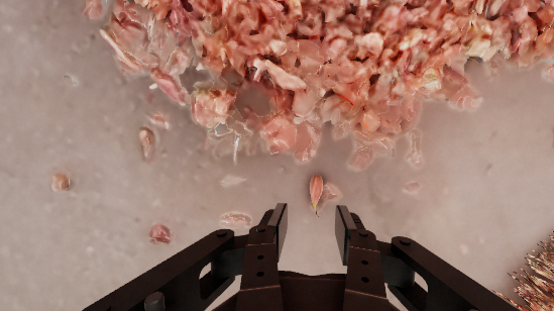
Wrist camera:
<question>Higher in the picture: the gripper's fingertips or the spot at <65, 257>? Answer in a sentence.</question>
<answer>The gripper's fingertips are higher in the picture.</answer>
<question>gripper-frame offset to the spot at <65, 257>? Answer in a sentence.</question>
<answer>The fingertips will meet the spot at <65, 257> after a gripper-frame move of 0.259 m to the left, 0.074 m down and 0.056 m forward.</answer>
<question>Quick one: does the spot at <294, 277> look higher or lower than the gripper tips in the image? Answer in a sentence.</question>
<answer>The spot at <294, 277> is lower in the image.</answer>
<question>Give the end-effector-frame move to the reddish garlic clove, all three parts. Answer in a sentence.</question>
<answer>Move 0.006 m to the right, 0.016 m up and 0.045 m forward.</answer>
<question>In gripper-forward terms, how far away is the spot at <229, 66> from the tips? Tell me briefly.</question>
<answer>0.053 m.</answer>
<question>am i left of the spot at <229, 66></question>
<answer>no</answer>
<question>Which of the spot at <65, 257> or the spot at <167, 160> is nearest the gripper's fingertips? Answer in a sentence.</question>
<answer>My pick is the spot at <167, 160>.</answer>
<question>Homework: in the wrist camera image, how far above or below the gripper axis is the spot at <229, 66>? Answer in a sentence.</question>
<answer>Move 0.116 m up.</answer>
